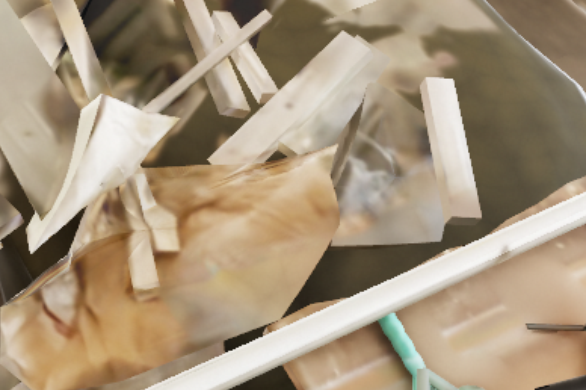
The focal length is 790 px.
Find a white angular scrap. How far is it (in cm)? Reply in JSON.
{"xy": [126, 138], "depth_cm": 125.0}
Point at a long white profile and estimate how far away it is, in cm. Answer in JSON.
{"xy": [541, 225], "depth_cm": 89.6}
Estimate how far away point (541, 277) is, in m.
0.904
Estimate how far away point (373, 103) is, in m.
1.428
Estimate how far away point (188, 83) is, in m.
1.530
